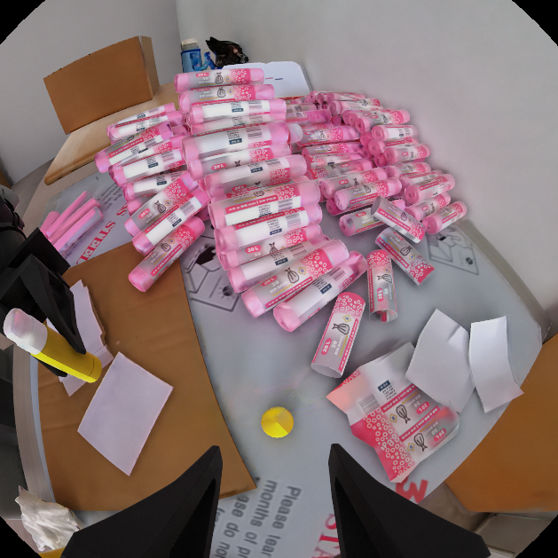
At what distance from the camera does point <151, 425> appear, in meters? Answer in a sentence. The range from the camera to point <151, 425> is 0.186 m.
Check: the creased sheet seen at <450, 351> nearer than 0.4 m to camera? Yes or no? yes
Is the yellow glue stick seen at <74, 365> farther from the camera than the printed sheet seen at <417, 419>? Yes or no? no
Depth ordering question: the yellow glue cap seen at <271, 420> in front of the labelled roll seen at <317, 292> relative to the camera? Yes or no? yes
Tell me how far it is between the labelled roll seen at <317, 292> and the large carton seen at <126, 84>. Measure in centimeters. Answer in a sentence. The estimated distance from the large carton seen at <126, 84> to the labelled roll seen at <317, 292> is 94.0 cm.
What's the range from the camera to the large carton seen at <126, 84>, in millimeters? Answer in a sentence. The z-distance from the camera to the large carton seen at <126, 84> is 567 mm.
